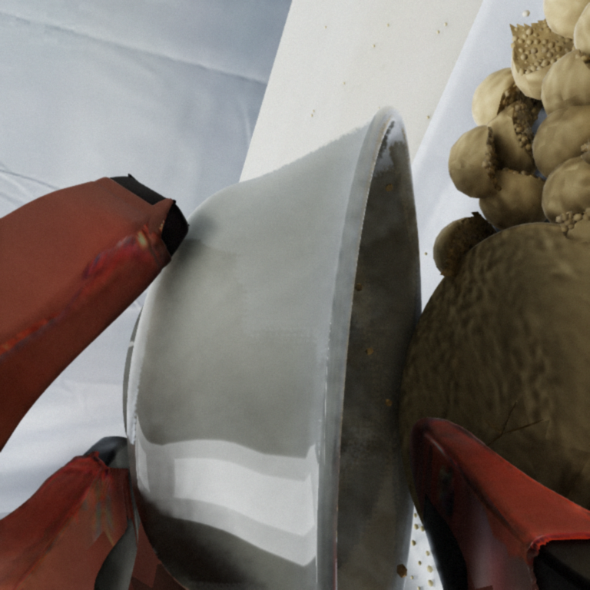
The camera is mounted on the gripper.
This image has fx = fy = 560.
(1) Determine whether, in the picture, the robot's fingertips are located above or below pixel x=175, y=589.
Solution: The robot's fingertips appear above pixel x=175, y=589 in the picture.
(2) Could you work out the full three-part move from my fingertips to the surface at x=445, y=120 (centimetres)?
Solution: Move the gripper 6.1 cm right, 7.0 cm up and 9.9 cm forward.
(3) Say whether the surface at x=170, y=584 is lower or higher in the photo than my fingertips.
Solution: The surface at x=170, y=584 is lower in the photo.
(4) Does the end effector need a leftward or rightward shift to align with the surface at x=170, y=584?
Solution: Easy: left.
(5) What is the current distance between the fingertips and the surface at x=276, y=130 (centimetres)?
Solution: Around 32.1 cm, I'd say.
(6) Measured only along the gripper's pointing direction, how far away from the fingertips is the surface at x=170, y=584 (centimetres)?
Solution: 2.9 cm ahead.
